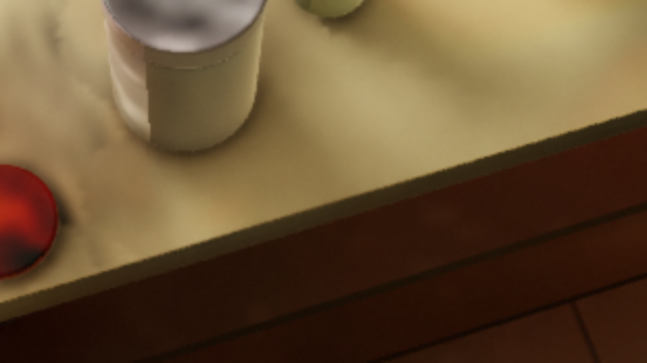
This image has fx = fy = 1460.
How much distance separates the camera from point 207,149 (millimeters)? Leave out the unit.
923
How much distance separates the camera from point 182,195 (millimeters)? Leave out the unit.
911
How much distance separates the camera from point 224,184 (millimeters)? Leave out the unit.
916
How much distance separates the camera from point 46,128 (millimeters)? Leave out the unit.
918
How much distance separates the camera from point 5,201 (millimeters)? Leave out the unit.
890
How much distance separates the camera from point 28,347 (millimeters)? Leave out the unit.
1255
